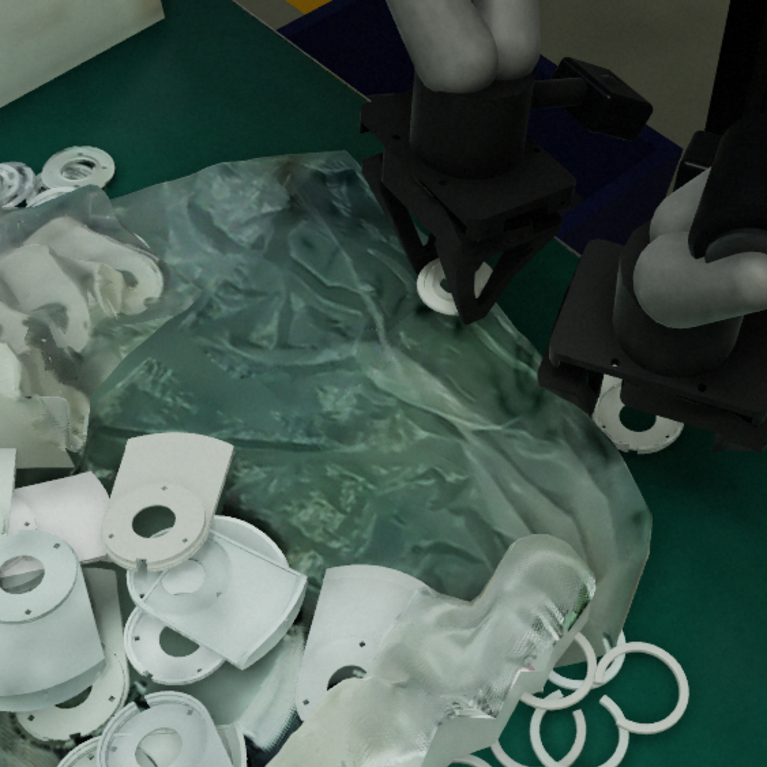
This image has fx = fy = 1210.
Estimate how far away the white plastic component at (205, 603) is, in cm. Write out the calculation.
Real span ≈ 5.6 cm
Edge pixels: (186, 637), (241, 543)
Span in pixels = √((241 − 186)² + (637 − 543)²) = 109 px
Depth = focal length × real span ÷ span in pixels = 1210 × 5.6 ÷ 109 = 62.2 cm
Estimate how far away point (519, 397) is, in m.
0.680
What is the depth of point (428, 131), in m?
0.569
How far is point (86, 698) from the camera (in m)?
0.585
